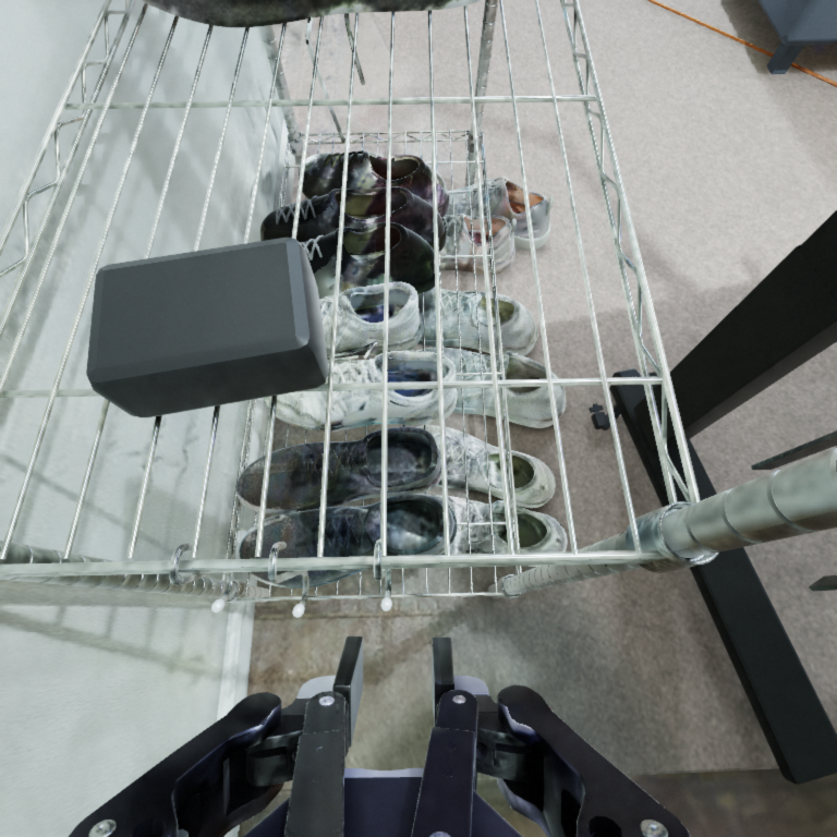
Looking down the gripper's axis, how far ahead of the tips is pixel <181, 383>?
2.2 centimeters more.

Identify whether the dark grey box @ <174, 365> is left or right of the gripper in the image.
I'd say left.

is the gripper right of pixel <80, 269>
yes

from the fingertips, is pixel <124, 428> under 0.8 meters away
yes

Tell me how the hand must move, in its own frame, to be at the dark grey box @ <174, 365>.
Shift 10.1 centimeters to the left, 12.3 centimeters up and 1.6 centimeters forward.

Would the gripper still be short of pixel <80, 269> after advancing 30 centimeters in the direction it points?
no

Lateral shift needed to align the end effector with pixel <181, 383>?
Best guess: 10.1 centimeters to the left.

